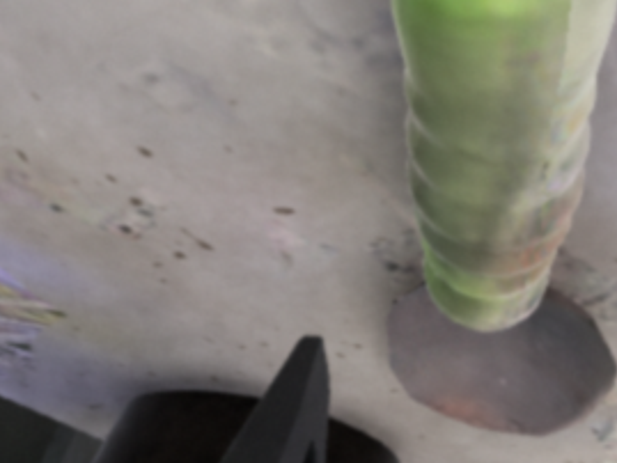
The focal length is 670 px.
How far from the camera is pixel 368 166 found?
173 mm

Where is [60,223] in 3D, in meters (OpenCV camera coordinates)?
(-0.078, -0.004, 0.237)

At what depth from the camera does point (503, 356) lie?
0.778 ft

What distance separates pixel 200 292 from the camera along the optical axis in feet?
0.841

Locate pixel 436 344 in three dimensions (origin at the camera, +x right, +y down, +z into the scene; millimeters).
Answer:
(47, 40, 238)

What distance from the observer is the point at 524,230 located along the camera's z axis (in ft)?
0.396

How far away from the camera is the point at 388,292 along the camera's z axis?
224 mm

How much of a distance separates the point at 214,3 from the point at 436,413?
22.3 cm

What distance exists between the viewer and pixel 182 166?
194 millimetres

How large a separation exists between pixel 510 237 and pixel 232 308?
15.6 centimetres

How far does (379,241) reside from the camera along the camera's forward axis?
0.658ft

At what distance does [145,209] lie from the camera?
217 millimetres

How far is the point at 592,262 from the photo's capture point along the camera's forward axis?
0.599 feet

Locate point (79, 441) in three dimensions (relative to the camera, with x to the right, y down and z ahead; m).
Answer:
(-0.181, 0.170, 0.612)
